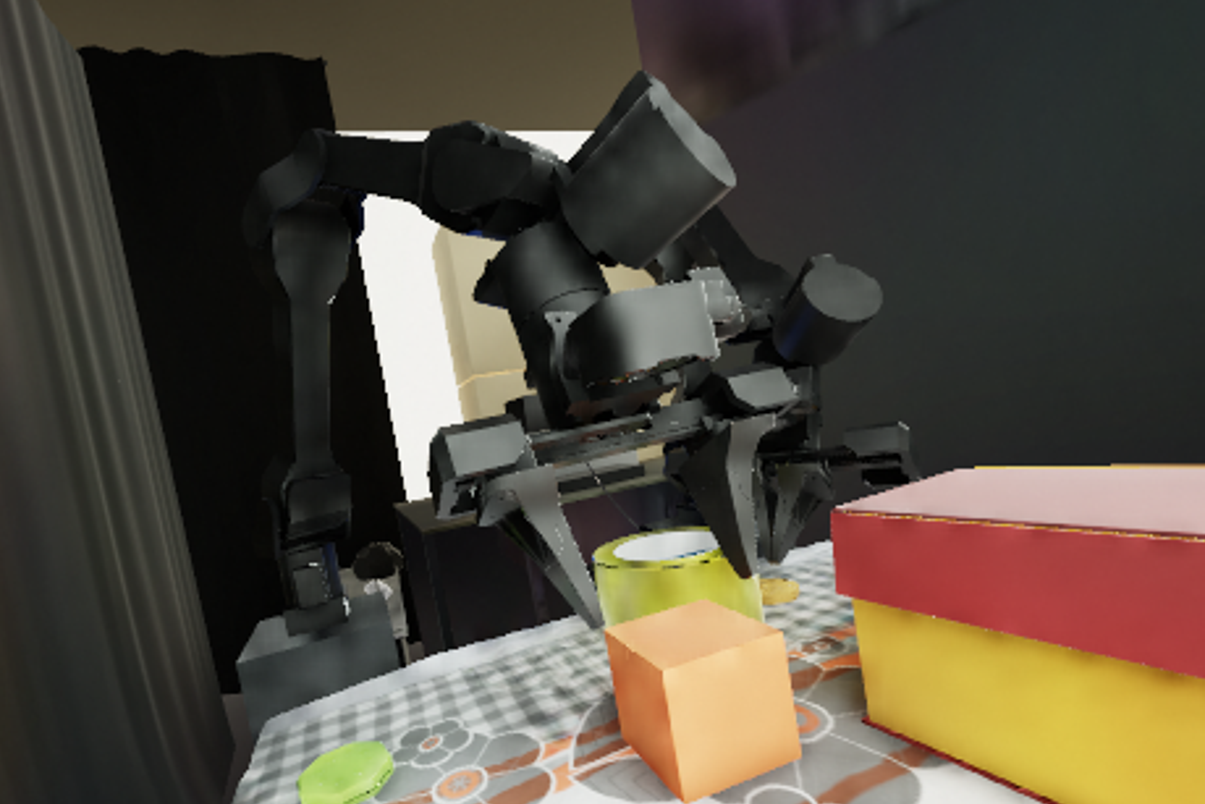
The orange block at (x=690, y=721) lies at a distance from the green round toy biscuit at (x=344, y=768) of about 172 millimetres.
Side to side, the width of the orange block is about 80 millimetres.
The distance between the lens and the orange block is 222 millimetres.
